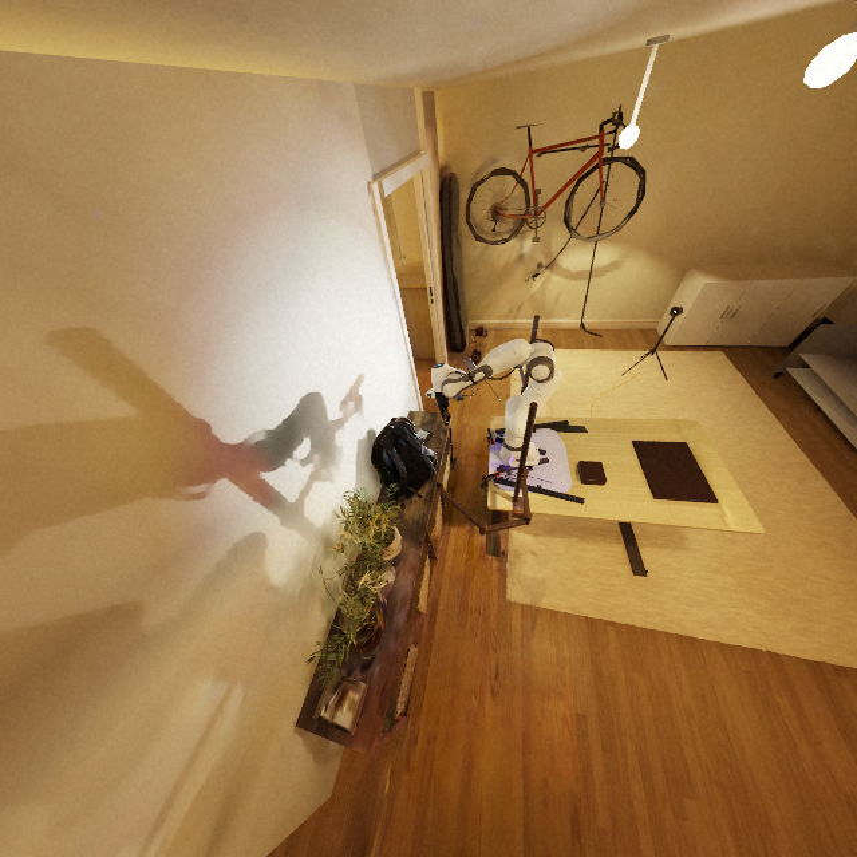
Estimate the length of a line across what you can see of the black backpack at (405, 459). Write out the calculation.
Real size ≈ 33.1 cm
Edge pixels: (379, 478), (424, 446)
Size in pixels = sqrt((424 - 379)^2 + (478 - 446)^2) = 55 px
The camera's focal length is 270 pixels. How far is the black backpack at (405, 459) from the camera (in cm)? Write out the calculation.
Depth = focal length * real size / size in pixels = 270 * 33.1 / 55 = 162.5 cm
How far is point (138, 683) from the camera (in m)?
0.58
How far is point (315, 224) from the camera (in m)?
1.02
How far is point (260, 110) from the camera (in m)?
0.77
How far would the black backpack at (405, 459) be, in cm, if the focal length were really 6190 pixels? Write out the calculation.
Depth = focal length * real size / size in pixels = 6190 * 33.1 / 55 = 3725.3 cm
